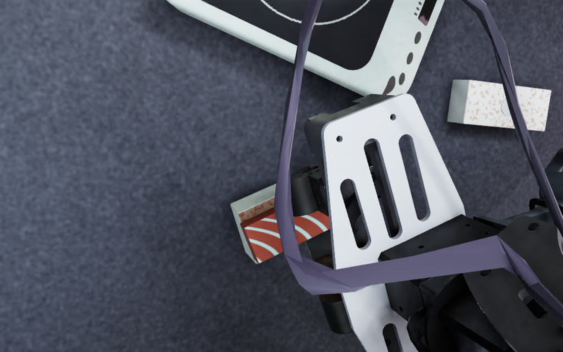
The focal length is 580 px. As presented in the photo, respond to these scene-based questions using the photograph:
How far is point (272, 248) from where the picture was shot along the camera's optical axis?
345 mm

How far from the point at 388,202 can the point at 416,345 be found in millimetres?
75

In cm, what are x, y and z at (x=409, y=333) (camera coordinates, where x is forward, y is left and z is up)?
(20.9, -4.6, -5.7)

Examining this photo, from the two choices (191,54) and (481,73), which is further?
(481,73)

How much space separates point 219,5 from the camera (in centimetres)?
32.0

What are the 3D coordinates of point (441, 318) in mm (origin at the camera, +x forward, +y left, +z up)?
(201, -56, -50)

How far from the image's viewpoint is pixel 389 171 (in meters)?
0.244

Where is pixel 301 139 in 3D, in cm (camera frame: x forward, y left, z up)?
(38.6, -1.3, 2.4)

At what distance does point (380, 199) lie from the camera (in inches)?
16.32

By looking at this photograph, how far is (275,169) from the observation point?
0.384m

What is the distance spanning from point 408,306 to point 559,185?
84 millimetres

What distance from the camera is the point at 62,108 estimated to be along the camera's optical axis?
33.3cm

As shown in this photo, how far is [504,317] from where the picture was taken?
0.540 ft

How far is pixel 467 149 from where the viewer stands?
432mm

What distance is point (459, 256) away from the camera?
0.512ft

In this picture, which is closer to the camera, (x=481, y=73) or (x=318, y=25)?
(x=318, y=25)

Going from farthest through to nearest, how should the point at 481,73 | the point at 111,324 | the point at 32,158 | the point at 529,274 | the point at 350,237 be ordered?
the point at 481,73, the point at 111,324, the point at 32,158, the point at 350,237, the point at 529,274

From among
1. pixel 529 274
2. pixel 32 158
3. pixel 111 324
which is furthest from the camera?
pixel 111 324

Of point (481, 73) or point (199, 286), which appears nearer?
point (199, 286)

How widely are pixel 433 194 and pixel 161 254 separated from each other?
188mm

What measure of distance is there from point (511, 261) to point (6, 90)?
0.924 feet

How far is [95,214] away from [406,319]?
0.200 meters

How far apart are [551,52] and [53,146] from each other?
14.36 inches
